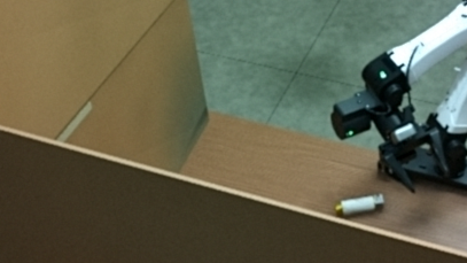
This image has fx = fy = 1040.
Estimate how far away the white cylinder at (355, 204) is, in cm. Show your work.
True size ≈ 10.2 cm
Edge pixels: (335, 208), (383, 201)
Size in the image = √((383 - 335)² + (208 - 201)²) = 49 px
Distance from the camera = focal length · true size / size in the image = 1040 · 10.2 / 49 = 216.5 cm
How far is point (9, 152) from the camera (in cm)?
141.3
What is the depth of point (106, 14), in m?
1.92
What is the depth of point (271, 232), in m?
1.27
